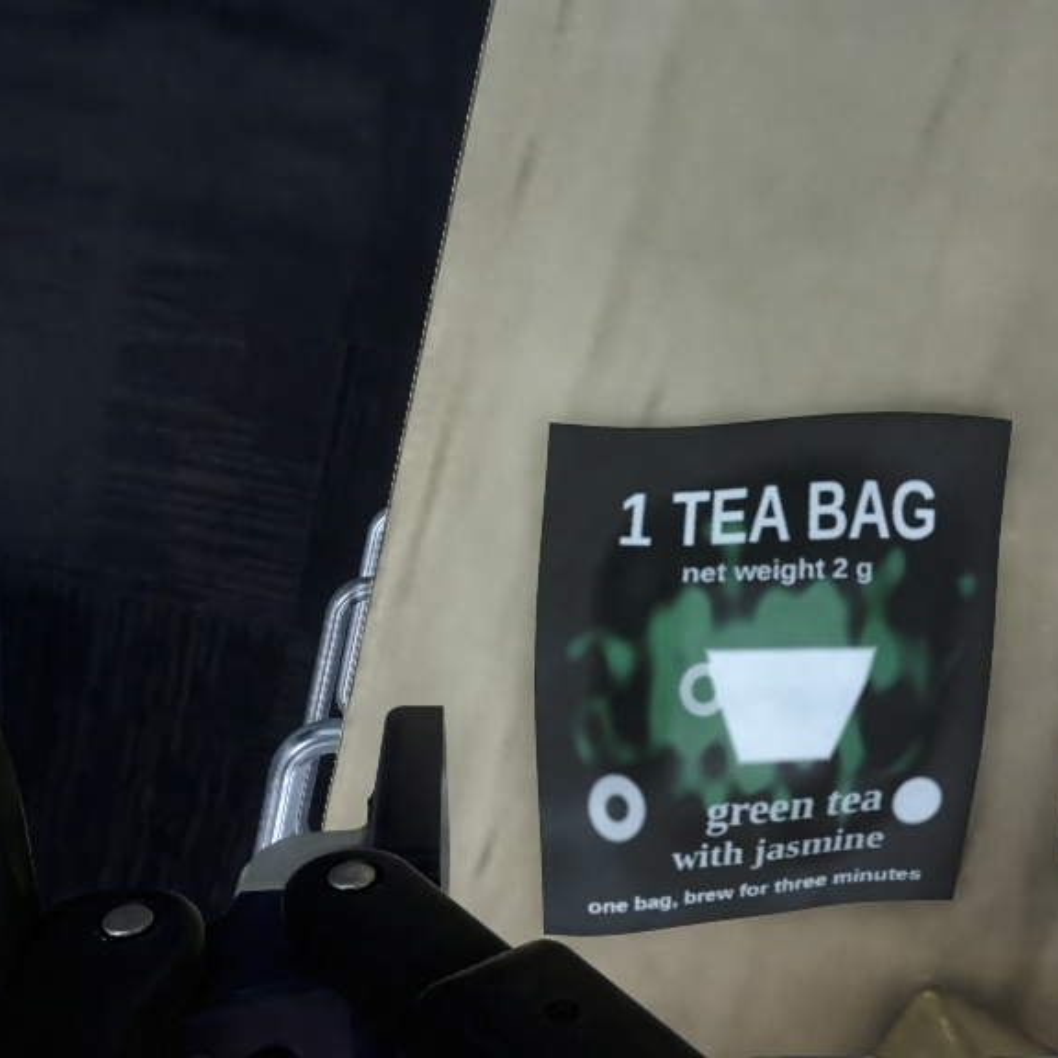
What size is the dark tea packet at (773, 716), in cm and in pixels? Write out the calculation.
Real size ≈ 7.3 cm
Endpoints: (773, 418), (773, 914)
Size in the image = 914 - 418 = 496 px
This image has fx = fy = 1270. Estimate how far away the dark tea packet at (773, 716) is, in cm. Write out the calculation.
Distance from the camera = focal length · real size / size in the image = 1270 · 7.3 / 496 = 18.7 cm
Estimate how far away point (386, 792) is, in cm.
13.2
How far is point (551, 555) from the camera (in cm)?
17.5
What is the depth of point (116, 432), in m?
1.046
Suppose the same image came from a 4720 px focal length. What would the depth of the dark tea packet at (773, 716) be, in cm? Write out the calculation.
Distance from the camera = focal length · real size / size in the image = 4720 · 7.3 / 496 = 69.5 cm
